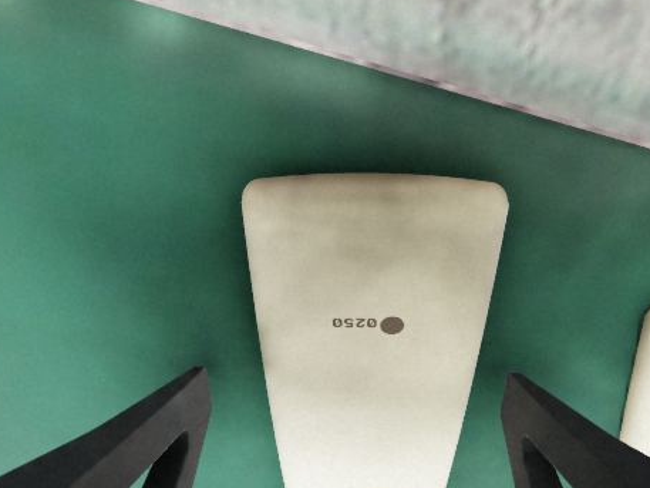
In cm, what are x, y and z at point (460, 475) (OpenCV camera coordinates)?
(4.6, 7.9, 14.9)

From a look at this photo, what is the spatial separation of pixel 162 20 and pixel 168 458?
87mm

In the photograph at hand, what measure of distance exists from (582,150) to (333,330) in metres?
0.064

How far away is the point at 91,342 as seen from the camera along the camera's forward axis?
123mm

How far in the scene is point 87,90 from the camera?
86 mm

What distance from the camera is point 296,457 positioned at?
13.0 cm

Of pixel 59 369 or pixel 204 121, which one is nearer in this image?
pixel 204 121

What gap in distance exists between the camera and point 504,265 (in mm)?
100

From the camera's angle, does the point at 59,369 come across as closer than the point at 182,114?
No

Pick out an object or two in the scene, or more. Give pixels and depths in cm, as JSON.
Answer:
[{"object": "beige phone case", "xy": [403, 272], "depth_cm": 9.1}]

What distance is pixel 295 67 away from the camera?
80mm

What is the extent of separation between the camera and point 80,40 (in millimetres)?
81

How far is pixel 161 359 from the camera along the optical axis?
0.125m

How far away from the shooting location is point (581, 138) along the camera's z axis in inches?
3.25

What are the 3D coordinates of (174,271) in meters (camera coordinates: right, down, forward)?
(-0.035, 0.006, 0.108)

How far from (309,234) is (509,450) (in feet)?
0.236

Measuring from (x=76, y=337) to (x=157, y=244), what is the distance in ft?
0.132

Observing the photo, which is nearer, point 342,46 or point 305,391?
point 342,46
